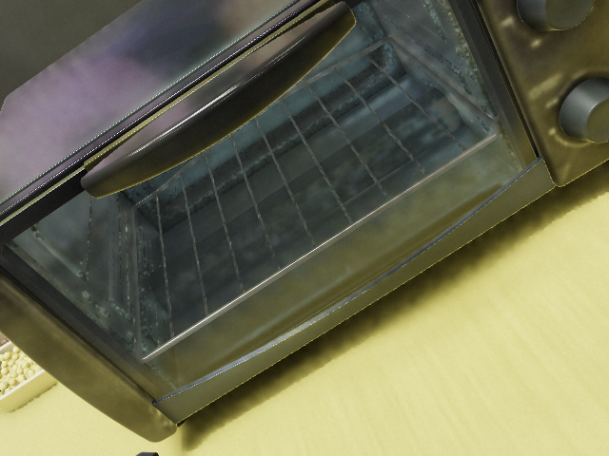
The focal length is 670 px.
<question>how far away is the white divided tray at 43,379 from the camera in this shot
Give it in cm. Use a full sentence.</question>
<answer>In camera coordinates, the white divided tray at 43,379 has a depth of 58.1 cm.</answer>
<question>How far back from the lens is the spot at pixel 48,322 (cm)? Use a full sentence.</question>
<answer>The spot at pixel 48,322 sits 36.6 cm from the camera.</answer>
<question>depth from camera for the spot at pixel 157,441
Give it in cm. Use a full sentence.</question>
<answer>The z-distance from the camera to the spot at pixel 157,441 is 43.2 cm.</answer>
